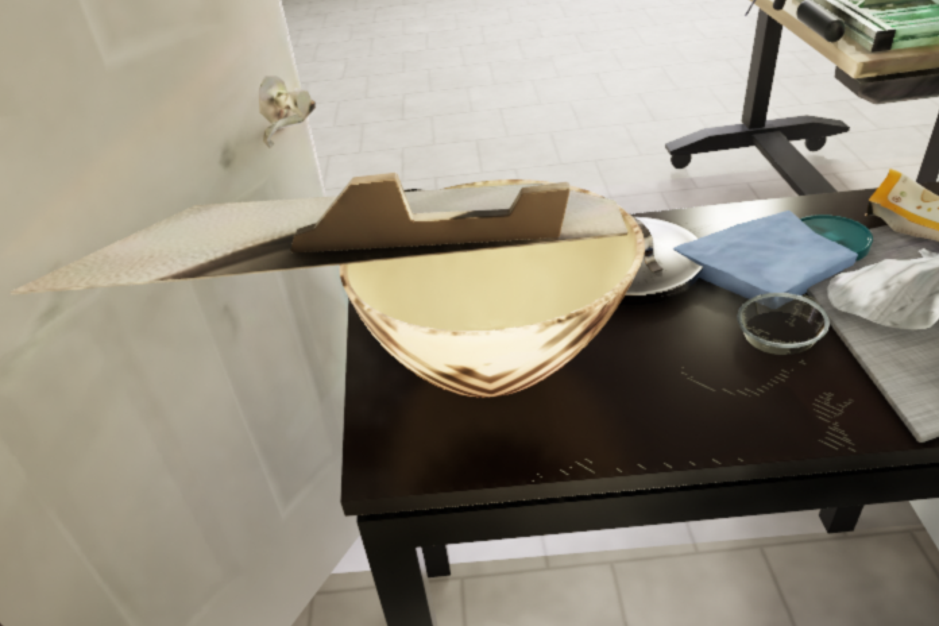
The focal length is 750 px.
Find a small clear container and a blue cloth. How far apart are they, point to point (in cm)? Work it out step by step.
Small clear container: at (766, 331), depth ~ 85.3 cm
Blue cloth: at (729, 258), depth ~ 92.0 cm
Difference in the image plane ~ 9.9 cm
Depth difference = 92.0 - 85.3 = 6.7 cm
Distance = sqrt(difference in the image plane**2 + depth difference**2) = sqrt(9.9**2 + 6.7**2) = 12.0 cm
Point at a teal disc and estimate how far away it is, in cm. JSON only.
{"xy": [858, 235], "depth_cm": 95.0}
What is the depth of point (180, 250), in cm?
77.4
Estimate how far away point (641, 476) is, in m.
0.716
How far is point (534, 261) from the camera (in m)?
0.861
